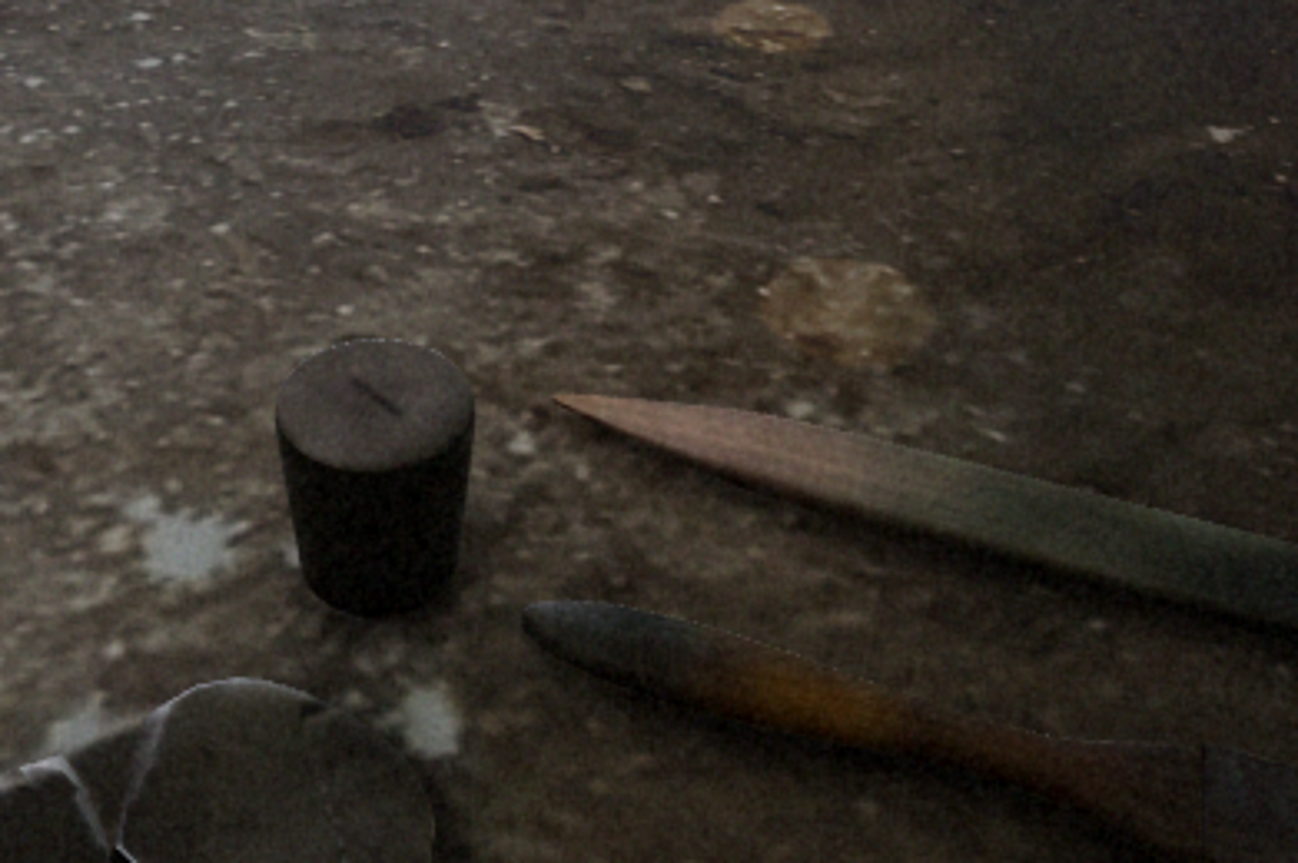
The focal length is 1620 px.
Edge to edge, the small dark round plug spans 3.1 centimeters.
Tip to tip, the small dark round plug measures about 4.9 centimeters.
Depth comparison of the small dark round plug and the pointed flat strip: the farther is the pointed flat strip.
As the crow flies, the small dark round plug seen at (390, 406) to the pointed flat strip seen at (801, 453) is 9.1 centimeters.
